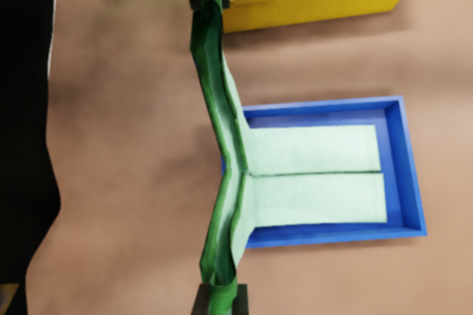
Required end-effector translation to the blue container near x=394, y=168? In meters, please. right: 0.277, up: 0.064 and forward: 0.261
